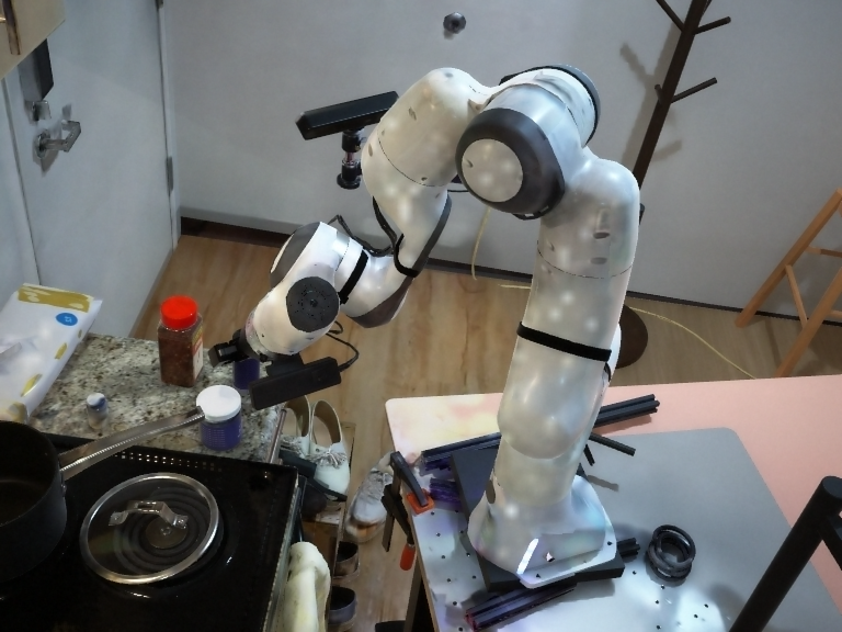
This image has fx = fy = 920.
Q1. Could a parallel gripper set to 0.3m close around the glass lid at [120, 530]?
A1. yes

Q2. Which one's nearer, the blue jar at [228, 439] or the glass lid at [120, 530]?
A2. the glass lid

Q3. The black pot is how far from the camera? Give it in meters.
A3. 1.2m

